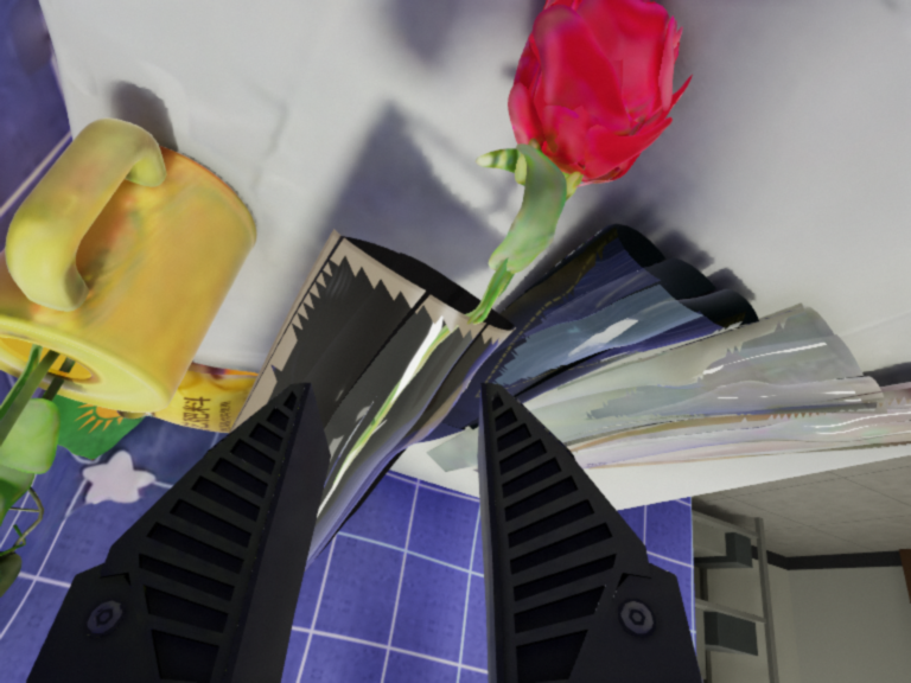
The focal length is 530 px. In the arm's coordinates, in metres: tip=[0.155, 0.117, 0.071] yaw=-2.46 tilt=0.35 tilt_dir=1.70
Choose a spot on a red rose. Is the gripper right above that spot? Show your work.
Red rose: at (618, 101)
Going straight down, the gripper lands at: (496, 46)
Error right in the image ~ 0.043 m
Error up in the image ~ 0.014 m, after correcting for the viewing angle (in raw pixels, the point is below the landing spot)
Image right, in the arm's axes = (cos(yaw), sin(yaw)) = (cos(-2.46), sin(-2.46)) = (-0.777, -0.630)
Image up, in the arm's axes = (-sin(yaw), cos(yaw)) = (0.630, -0.777)
Move = error right * image right + error up * image up = 0.043 * (-0.777, -0.630) + 0.014 * (0.630, -0.777) = (-0.025, -0.038) m
Target = tip + move = (0.155, 0.117) + (-0.025, -0.038) = (0.130, 0.079) m
Distance to move = sqrt((-0.025)**2 + (-0.038)**2) = 0.045 m
Lined up (within 0.02 m)? 0.045 >= 0.02, so no
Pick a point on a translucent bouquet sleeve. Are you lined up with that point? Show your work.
Translucent bouquet sleeve: at (808, 369)
Going straight down, the gripper lands at: (496, 46)
Error right in the image ~ 0.189 m
Error up in the image ~ -0.148 m
Image right, in the arm's axes = (cos(yaw), sin(yaw)) = (cos(-2.46), sin(-2.46)) = (-0.777, -0.630)
Image up, in the arm's axes = (-sin(yaw), cos(yaw)) = (0.630, -0.777)
Move = error right * image right + error up * image up = 0.189 * (-0.777, -0.630) + (-0.148) * (0.630, -0.777) = (-0.240, -0.004) m
Target = tip + move = (0.155, 0.117) + (-0.240, -0.004) = (-0.085, 0.113) m
Distance to move = sqrt((-0.240)**2 + (-0.004)**2) = 0.240 m
Lined up (within 0.02 m)? 0.240 >= 0.02, so no
